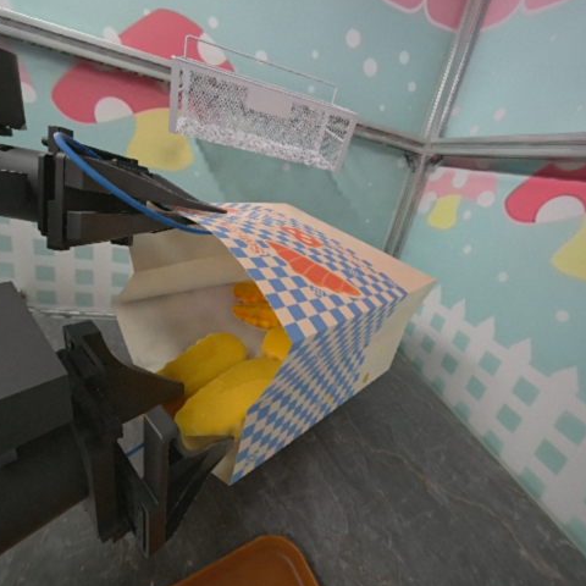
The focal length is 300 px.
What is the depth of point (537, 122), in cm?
45.2
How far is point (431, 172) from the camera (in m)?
0.64
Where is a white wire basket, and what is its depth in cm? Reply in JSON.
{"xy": [276, 106], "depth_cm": 39.1}
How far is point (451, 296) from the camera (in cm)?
56.1
